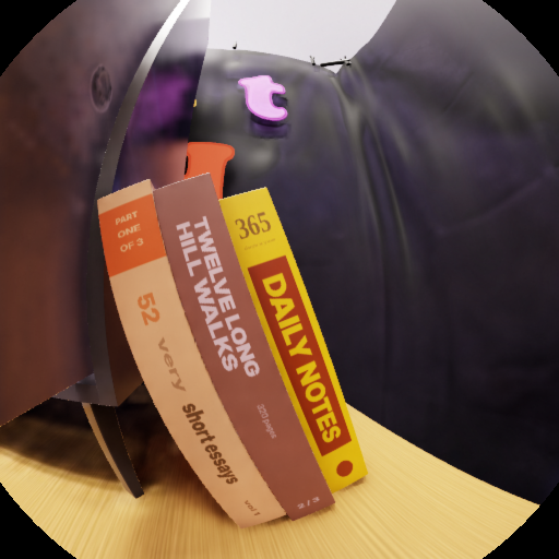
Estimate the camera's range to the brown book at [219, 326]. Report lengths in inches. The estimated depth of the brown book at [219, 326] from the camera is 5.0 inches.
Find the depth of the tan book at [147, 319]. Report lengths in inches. From where the picture was taken, the tan book at [147, 319] is about 4.7 inches away.
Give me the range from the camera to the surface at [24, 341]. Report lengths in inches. The distance from the camera to the surface at [24, 341] is 2.6 inches.
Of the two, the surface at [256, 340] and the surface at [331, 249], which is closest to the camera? Between the surface at [256, 340] and the surface at [331, 249], the one more in the foreground is the surface at [256, 340].
